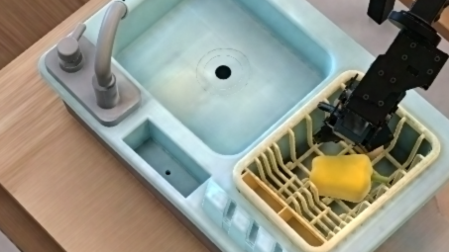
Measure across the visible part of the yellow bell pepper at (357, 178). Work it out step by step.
Real size ≈ 8.0 cm
Opposite edges: (309, 178), (388, 178)
Apparent size = 388 - 309 = 79 px
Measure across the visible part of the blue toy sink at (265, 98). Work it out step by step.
Real size ≈ 26.7 cm
Opposite edges: (161, 204), (337, 26)
Apparent size = √((337 - 161)² + (204 - 26)²) = 250 px
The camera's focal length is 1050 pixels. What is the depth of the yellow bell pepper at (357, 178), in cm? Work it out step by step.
Depth = focal length × real size / apparent size = 1050 × 8.0 / 79 = 106.3 cm
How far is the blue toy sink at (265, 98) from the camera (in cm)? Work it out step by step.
Depth = focal length × real size / apparent size = 1050 × 26.7 / 250 = 112.1 cm
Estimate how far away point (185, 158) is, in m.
1.077
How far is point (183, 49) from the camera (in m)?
1.175
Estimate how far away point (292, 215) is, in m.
1.069
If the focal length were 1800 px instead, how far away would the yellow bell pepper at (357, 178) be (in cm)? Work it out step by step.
Depth = focal length × real size / apparent size = 1800 × 8.0 / 79 = 182.3 cm
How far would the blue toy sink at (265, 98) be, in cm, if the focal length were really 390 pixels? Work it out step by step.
Depth = focal length × real size / apparent size = 390 × 26.7 / 250 = 41.7 cm
